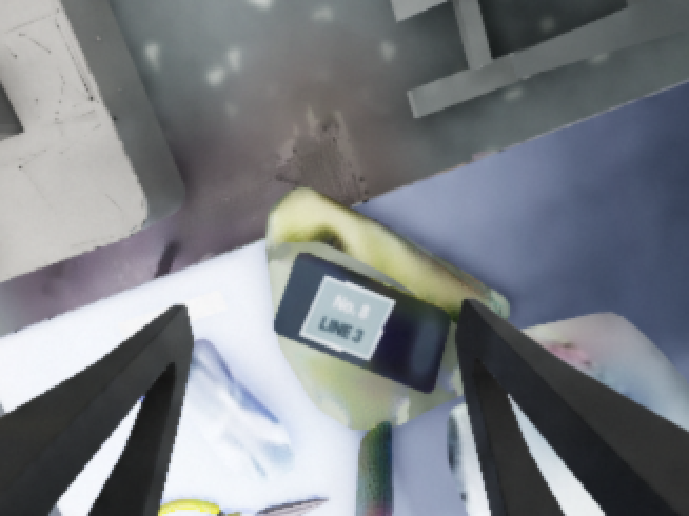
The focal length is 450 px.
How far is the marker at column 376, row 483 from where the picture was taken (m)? 0.418
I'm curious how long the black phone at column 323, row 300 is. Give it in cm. 14.4
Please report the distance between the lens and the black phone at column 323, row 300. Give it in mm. 378
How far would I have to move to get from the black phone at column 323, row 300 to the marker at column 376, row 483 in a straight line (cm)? 18.8
